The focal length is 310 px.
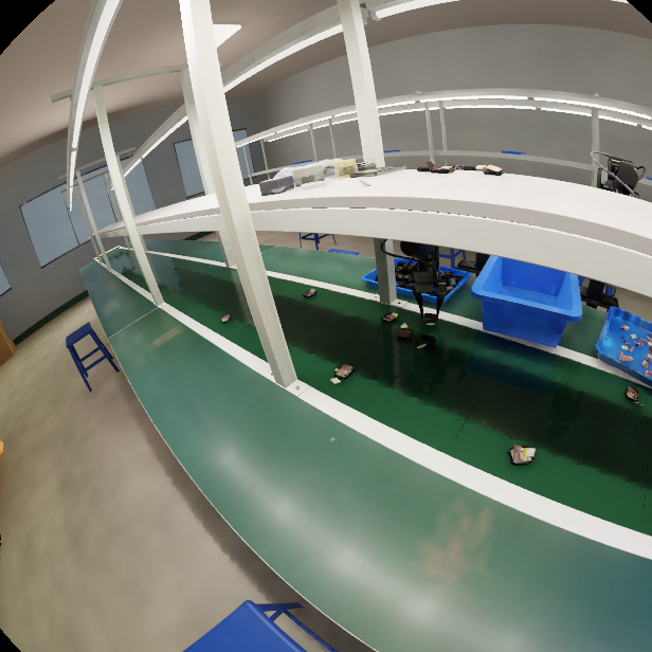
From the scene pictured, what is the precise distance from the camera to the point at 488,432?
49.7 cm

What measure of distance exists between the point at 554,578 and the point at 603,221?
0.462 metres

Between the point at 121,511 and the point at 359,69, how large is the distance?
208.5 centimetres

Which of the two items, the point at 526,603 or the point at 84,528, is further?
the point at 84,528

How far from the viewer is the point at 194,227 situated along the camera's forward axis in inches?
28.20

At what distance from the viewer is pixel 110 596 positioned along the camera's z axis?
29.45 inches

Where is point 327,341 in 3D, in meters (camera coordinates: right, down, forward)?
(0.004, 0.042, 0.847)

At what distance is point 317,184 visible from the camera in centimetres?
52.1

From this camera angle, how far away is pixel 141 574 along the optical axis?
0.873 meters

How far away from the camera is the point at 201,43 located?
33.2 cm

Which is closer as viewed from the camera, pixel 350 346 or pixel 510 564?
pixel 510 564

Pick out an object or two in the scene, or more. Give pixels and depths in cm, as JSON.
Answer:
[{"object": "blue tray", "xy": [610, 345], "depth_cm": 58.5}]

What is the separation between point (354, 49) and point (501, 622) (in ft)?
3.839

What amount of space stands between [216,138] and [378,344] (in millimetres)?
609

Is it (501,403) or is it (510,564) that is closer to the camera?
(510,564)

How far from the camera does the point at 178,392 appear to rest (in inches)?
30.00

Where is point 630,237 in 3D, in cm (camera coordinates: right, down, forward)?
(26.0, -8.2, 16.3)

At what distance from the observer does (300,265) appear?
141.1 centimetres
